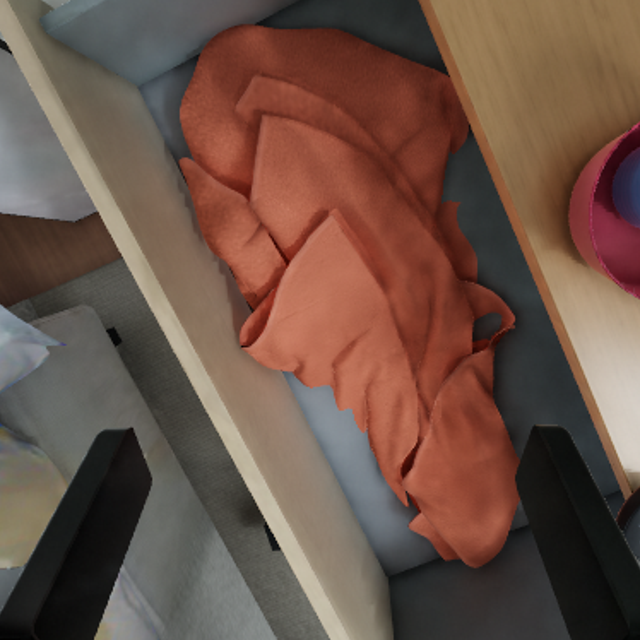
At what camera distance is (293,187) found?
459 mm

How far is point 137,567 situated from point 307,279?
2.174ft

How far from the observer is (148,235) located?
15.33 inches

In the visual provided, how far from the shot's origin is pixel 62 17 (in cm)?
35.7

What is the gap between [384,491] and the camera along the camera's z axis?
617mm

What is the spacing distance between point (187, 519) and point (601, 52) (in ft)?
3.50

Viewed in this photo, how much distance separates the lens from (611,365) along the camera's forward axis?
0.32 meters

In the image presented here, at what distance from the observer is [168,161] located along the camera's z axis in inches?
20.14

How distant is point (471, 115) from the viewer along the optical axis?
29.2cm

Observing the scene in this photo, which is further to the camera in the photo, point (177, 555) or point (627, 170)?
point (177, 555)

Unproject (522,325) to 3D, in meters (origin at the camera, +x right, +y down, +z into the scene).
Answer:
(0.255, 0.005, 0.547)

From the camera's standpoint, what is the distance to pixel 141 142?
458 mm

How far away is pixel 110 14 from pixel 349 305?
35.4cm

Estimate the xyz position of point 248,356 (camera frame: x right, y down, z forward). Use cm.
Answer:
(-7.6, 3.8, 49.8)

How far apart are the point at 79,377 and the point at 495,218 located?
31.06 inches

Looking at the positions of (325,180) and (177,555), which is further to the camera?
(177,555)

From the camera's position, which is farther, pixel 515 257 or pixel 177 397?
pixel 177 397
